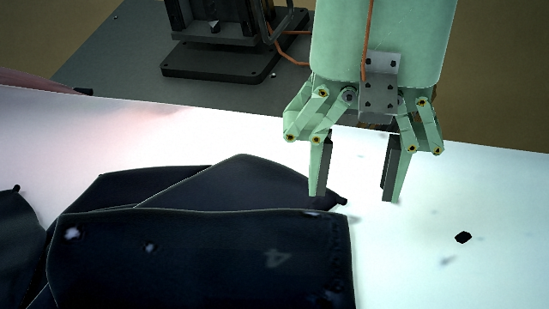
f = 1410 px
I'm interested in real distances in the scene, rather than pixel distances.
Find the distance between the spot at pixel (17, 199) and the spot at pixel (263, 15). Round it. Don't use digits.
Seventy-eight centimetres
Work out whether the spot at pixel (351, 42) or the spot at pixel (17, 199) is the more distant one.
The spot at pixel (17, 199)
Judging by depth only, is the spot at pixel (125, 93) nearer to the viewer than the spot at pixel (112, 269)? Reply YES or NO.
NO
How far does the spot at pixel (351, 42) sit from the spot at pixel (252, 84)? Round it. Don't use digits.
One hundred four centimetres
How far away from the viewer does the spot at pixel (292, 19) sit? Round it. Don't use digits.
Two hundred thirteen centimetres
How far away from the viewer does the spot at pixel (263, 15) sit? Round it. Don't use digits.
One hundred ninety-nine centimetres
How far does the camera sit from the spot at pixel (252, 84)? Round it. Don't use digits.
Two hundred three centimetres
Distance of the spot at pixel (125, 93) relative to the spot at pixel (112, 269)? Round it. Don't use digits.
Ninety-eight centimetres
